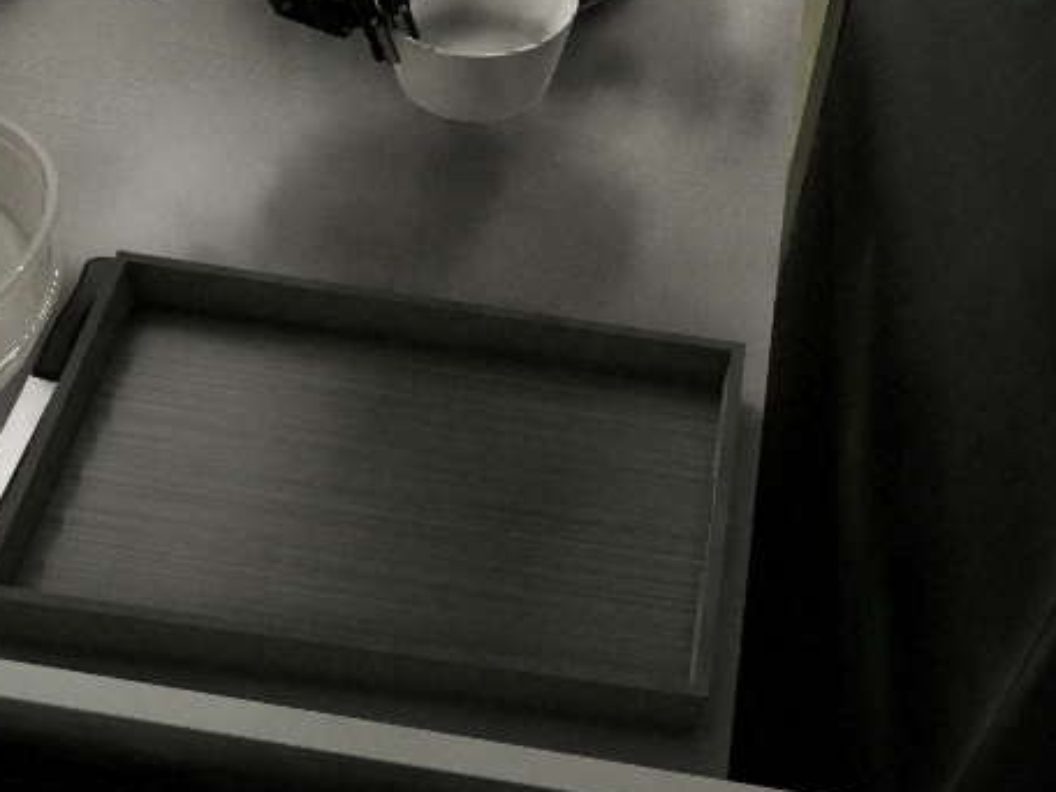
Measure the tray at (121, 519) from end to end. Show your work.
Actual span ≈ 38.4 cm
Edge pixels: (32, 440), (724, 534)
Span in pixels = √((724 - 32)² + (534 - 440)²) = 698 px
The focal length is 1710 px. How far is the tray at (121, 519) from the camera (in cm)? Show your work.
Depth = focal length × actual span / span in pixels = 1710 × 38.4 / 698 = 94.1 cm
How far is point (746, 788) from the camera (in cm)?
79.3
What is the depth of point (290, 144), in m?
1.148
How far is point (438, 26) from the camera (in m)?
1.152
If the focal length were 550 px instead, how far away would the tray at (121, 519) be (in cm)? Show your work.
Depth = focal length × actual span / span in pixels = 550 × 38.4 / 698 = 30.3 cm
